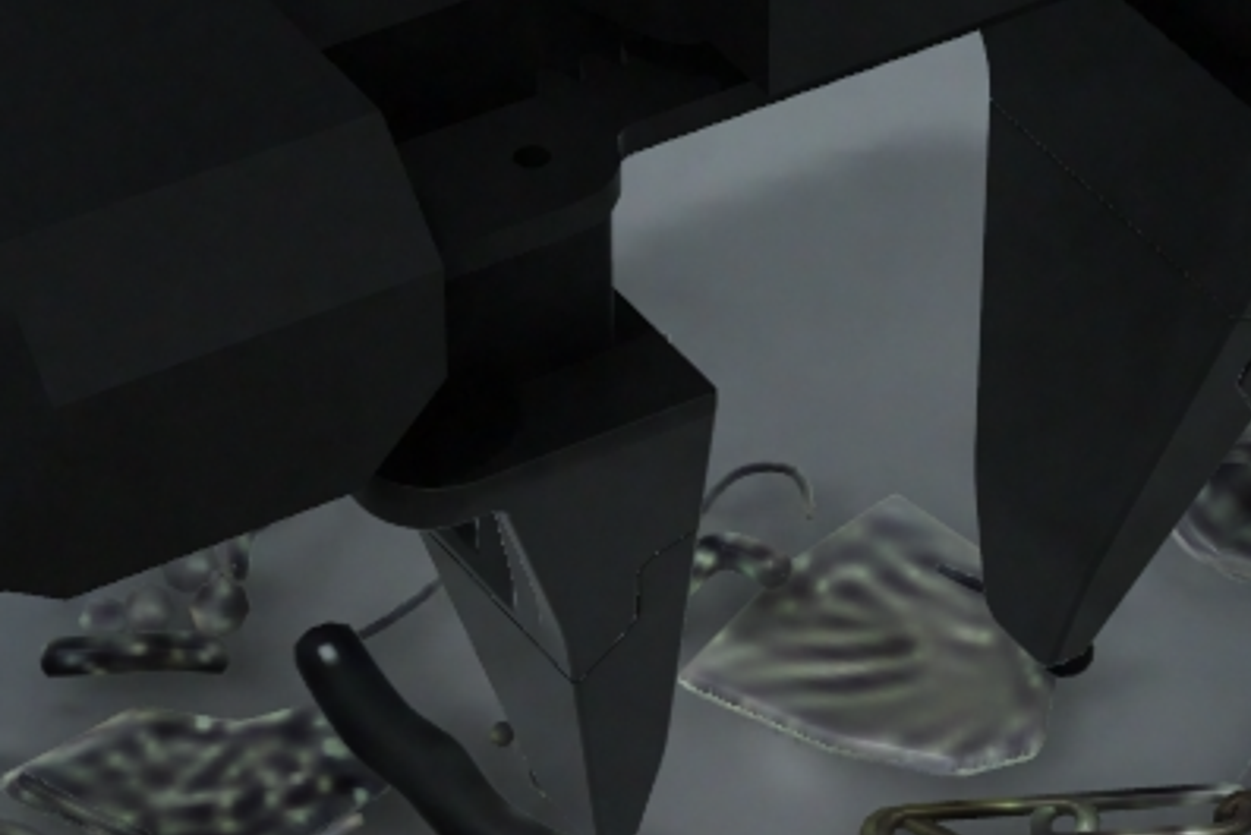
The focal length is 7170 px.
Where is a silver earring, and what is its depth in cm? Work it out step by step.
Position in the image: (259, 779)
Edges: (12, 798), (383, 792)
Size in the image = √((383 - 12)² + (798 - 792)²) = 371 px
Actual size ≈ 3.7 cm
Depth = focal length × actual size / size in the image = 7170 × 3.7 / 371 = 71.5 cm
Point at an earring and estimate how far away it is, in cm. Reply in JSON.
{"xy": [899, 653], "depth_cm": 72.9}
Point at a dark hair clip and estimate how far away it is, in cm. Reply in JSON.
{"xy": [505, 833], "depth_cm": 69.7}
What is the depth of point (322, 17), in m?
0.562
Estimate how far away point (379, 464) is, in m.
0.551
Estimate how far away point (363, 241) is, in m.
0.540
